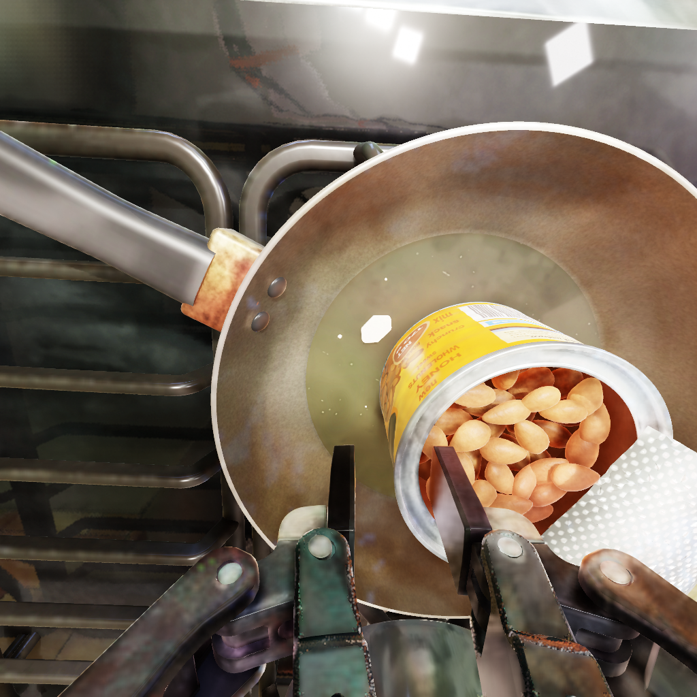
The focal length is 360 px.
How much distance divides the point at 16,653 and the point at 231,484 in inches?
14.04

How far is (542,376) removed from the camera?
138 mm

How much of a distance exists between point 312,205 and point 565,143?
7.9cm

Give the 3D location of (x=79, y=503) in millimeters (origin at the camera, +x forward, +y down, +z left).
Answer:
(284, 121, 210)

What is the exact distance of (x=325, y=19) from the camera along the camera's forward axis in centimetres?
17.5

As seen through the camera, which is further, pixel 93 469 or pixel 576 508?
pixel 93 469

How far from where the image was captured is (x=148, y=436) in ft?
0.871

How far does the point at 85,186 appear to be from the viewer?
11.5 centimetres

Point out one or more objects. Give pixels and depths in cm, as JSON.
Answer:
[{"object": "flat white hexagon", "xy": [376, 330], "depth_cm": 16.3}, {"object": "stove grate", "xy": [62, 469], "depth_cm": 19.5}]

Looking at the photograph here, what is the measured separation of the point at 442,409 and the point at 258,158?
0.177m

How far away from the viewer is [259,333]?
0.468ft

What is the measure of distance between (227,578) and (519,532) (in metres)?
0.068

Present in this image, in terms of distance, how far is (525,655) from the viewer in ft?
0.182

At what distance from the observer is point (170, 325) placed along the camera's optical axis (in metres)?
0.239

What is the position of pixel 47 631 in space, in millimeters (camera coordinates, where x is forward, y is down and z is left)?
(328, 257, 273)

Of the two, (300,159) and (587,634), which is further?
(300,159)

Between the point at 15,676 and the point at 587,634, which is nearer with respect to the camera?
the point at 587,634

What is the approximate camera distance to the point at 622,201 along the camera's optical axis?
125mm
